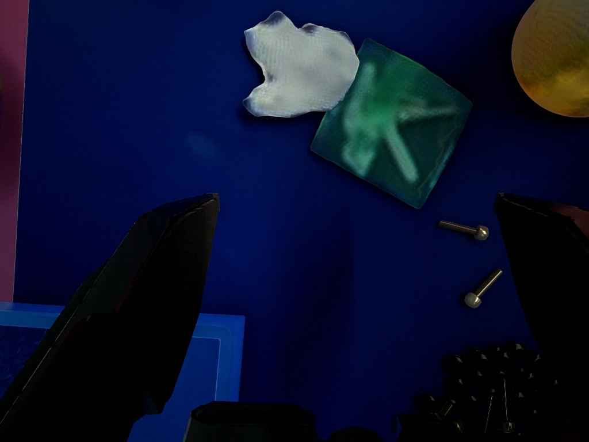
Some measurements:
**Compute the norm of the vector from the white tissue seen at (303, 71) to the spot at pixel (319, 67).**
0.7 centimetres

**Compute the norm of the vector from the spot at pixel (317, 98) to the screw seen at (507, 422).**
15.0 centimetres

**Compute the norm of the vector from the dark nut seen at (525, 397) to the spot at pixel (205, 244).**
14.4 centimetres

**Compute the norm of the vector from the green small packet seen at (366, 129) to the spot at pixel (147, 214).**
11.7 centimetres

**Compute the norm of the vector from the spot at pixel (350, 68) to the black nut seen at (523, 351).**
13.7 centimetres

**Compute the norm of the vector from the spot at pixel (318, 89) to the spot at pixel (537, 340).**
12.2 centimetres

